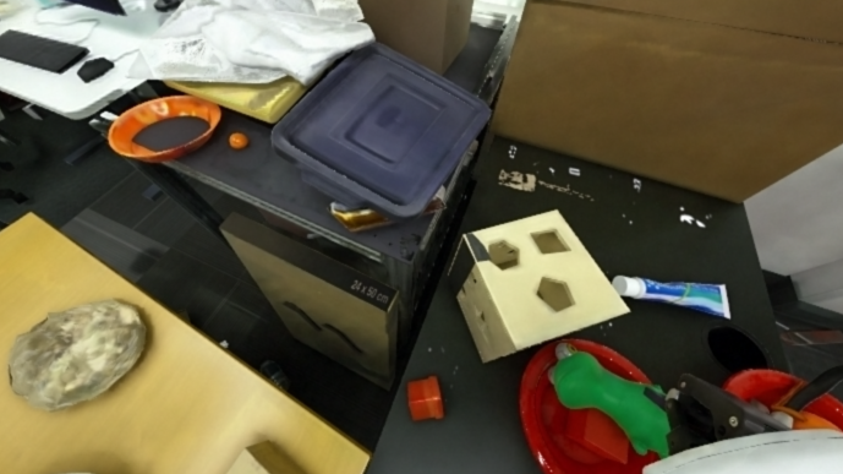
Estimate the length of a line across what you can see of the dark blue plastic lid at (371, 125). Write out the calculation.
Real span ≈ 26.9 cm
Opposite edges: (315, 85), (446, 179)
Span in the image = √((446 - 315)² + (179 - 85)²) = 161 px
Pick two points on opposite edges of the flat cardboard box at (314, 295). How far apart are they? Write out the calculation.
Real span ≈ 45.3 cm
Opposite edges: (233, 250), (396, 342)
Span in the image = √((396 - 233)² + (342 - 250)²) = 187 px
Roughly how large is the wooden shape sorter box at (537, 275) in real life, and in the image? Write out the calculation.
Real span ≈ 18.3 cm
Opposite edges: (460, 304), (590, 257)
Span in the image = √((590 - 460)² + (304 - 257)²) = 138 px
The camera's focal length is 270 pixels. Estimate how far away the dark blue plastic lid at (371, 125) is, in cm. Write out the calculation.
Depth = focal length × real span / span in the image = 270 × 26.9 / 161 = 45.1 cm
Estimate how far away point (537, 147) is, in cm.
63.2
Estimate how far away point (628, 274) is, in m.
0.467
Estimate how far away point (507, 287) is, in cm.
31.5
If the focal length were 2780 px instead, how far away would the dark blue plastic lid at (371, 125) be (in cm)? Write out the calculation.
Depth = focal length × real span / span in the image = 2780 × 26.9 / 161 = 464.5 cm
